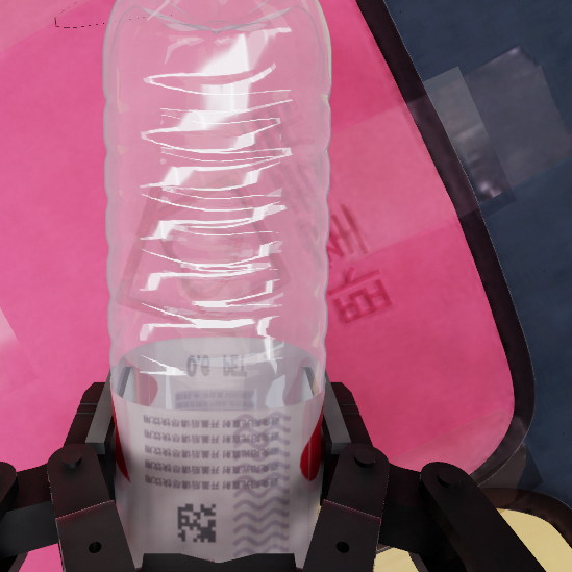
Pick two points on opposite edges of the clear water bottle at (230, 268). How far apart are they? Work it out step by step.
Actual size ≈ 5.7 cm
Edges: (106, 268), (329, 268)
Size in pixels = 329 - 106 = 223 px
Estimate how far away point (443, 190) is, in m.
0.228
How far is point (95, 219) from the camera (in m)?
0.235
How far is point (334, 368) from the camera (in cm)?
23.8
